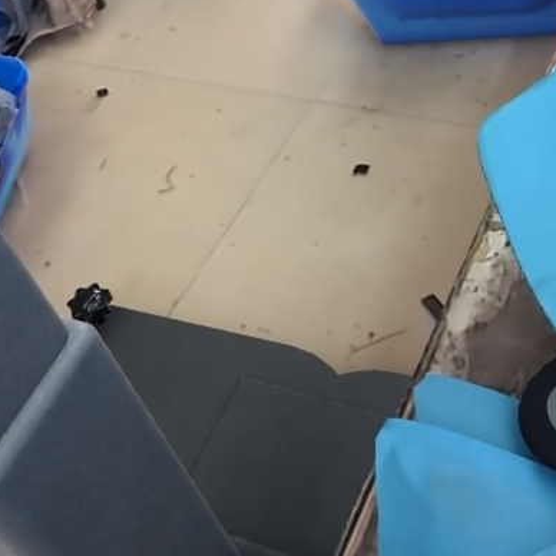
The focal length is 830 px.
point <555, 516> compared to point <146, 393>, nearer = point <555, 516>
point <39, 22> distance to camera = 188 centimeters
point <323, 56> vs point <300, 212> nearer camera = point <300, 212>
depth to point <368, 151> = 147 centimeters
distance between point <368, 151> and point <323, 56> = 32 centimeters
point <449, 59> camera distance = 158 centimeters
